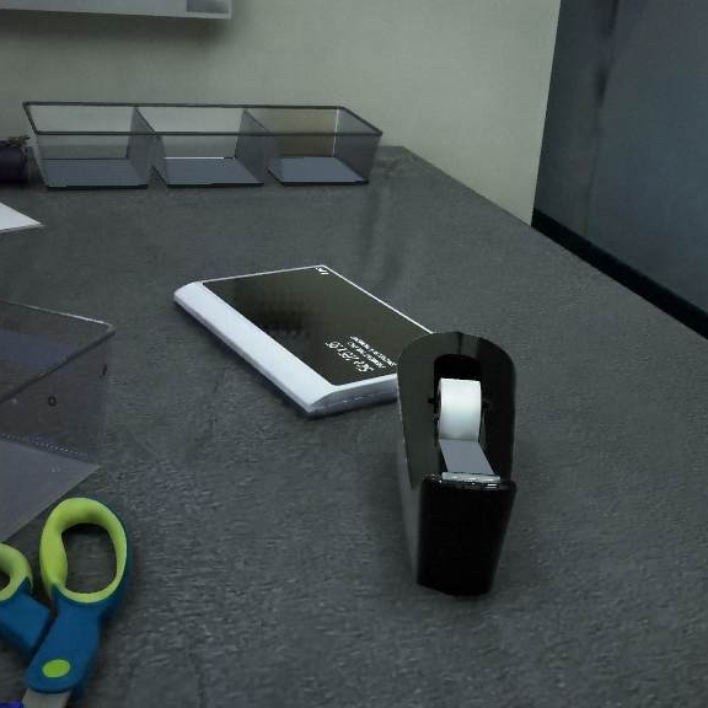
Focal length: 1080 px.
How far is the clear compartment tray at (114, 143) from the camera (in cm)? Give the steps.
Real size ~ 32.3 cm
Edges: (32, 146), (378, 146)
Size in pixels = 378 - 32 = 346 px
Depth = focal length * real size / size in pixels = 1080 * 32.3 / 346 = 100.8 cm
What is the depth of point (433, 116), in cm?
128.5
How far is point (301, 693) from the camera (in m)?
0.417
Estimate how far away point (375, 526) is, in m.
0.532
